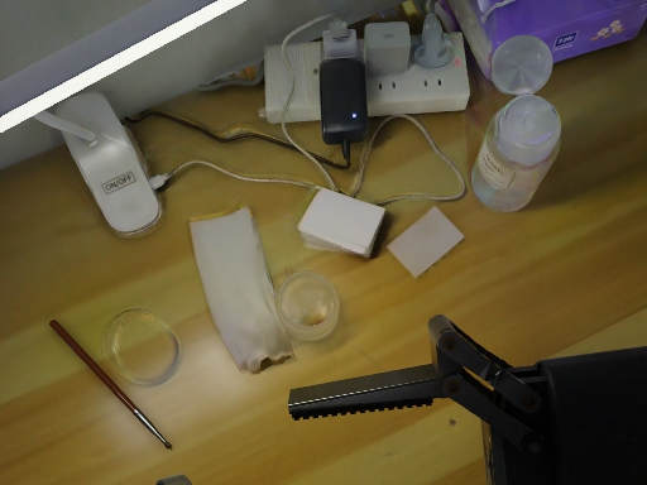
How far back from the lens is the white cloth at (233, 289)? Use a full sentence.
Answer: Relative to the camera, the white cloth at (233, 289) sits at a depth of 23.6 inches.
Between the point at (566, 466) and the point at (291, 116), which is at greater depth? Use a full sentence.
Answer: Between the point at (566, 466) and the point at (291, 116), the greater distance from the camera belongs to the point at (291, 116).
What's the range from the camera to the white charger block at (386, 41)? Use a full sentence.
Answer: The white charger block at (386, 41) lies at roughly 24.1 inches from the camera.
